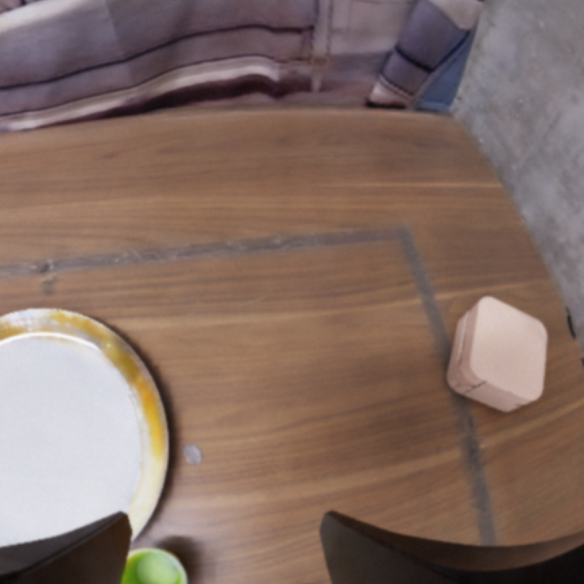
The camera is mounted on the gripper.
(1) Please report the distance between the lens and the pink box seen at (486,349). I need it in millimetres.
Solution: Its depth is about 354 mm.
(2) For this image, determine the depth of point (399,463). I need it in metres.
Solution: Estimated at 0.342 m.
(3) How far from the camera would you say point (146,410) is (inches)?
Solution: The depth is 12.6 in.
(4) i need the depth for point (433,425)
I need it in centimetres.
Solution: 36.4 cm, roughly.
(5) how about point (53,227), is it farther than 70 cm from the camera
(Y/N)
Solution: N
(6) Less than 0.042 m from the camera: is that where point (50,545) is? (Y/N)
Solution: N
